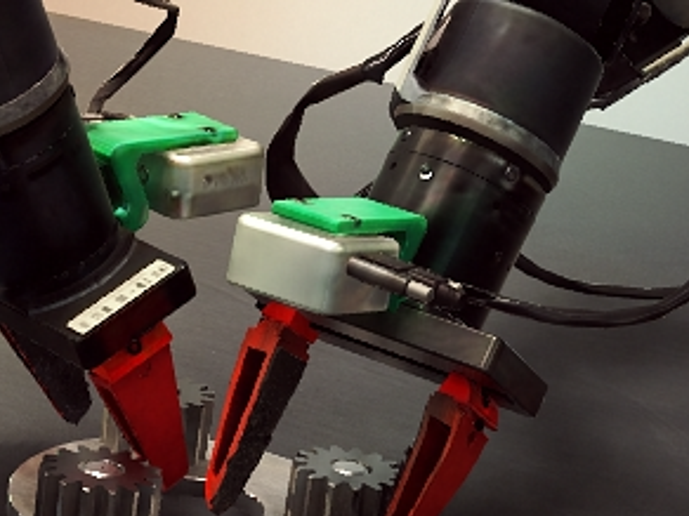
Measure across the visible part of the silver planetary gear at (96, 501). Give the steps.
Real span ≈ 4.3 cm
Edges: (35, 496), (159, 508)
Span in pixels = √((159 - 35)² + (508 - 496)²) = 125 px
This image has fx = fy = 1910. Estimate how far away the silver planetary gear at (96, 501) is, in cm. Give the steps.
Depth = focal length · real span / span in pixels = 1910 · 4.3 / 125 = 65.7 cm
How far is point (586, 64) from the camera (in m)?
0.672
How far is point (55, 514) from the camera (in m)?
0.647
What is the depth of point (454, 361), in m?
0.634
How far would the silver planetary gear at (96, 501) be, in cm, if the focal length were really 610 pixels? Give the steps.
Depth = focal length · real span / span in pixels = 610 · 4.3 / 125 = 21.0 cm
